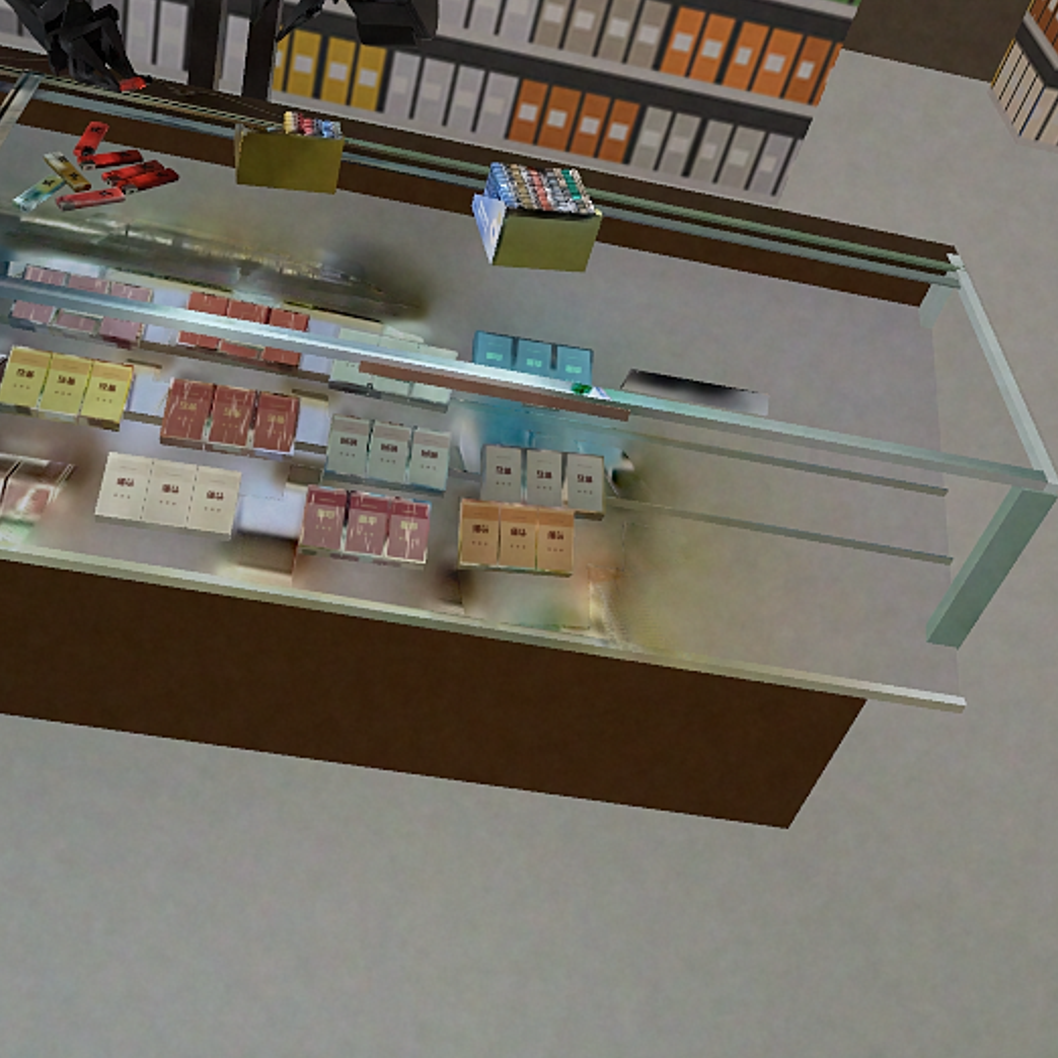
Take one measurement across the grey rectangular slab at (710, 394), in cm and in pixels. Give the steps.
Physical size ~ 17.5 cm
Edges: (626, 378), (767, 405)
Apparent size = sqrt((767 - 626)**2 + (405 - 378)**2) = 144 px
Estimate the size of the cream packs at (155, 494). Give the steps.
Physical size ~ 16.6 cm
Edges: (101, 486), (234, 506)
Apparent size = sqrt((234 - 101)**2 + (506 - 486)**2) = 134 px
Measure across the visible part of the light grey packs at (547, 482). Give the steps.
Physical size ~ 16.6 cm
Edges: (482, 475), (603, 488)
Apparent size = sqrt((603 - 482)**2 + (488 - 475)**2) = 122 px
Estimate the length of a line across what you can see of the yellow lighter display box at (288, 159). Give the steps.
Physical size ~ 13.6 cm
Edges: (235, 153), (340, 166)
Apparent size = sqrt((340 - 235)**2 + (166 - 153)**2) = 106 px
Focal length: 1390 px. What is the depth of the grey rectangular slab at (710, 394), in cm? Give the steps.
Distance from the camera = focal length * physical size / apparent size = 1390 * 17.5 / 144 = 168.9 cm
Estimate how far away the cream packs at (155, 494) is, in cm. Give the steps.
Distance from the camera = focal length * physical size / apparent size = 1390 * 16.6 / 134 = 172.2 cm
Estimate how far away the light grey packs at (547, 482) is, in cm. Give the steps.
Distance from the camera = focal length * physical size / apparent size = 1390 * 16.6 / 122 = 189.1 cm
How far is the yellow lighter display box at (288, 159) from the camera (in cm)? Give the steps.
Distance from the camera = focal length * physical size / apparent size = 1390 * 13.6 / 106 = 178.3 cm
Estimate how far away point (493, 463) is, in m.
1.861
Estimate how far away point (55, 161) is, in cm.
172.0
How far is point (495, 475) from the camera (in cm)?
185.3
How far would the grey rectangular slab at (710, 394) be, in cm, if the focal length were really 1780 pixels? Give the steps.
Distance from the camera = focal length * physical size / apparent size = 1780 * 17.5 / 144 = 216.3 cm
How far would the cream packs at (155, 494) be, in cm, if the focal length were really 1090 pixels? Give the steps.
Distance from the camera = focal length * physical size / apparent size = 1090 * 16.6 / 134 = 135.0 cm
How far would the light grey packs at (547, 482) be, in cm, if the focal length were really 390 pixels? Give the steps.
Distance from the camera = focal length * physical size / apparent size = 390 * 16.6 / 122 = 53.1 cm
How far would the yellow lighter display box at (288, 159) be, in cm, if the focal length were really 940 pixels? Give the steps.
Distance from the camera = focal length * physical size / apparent size = 940 * 13.6 / 106 = 120.6 cm
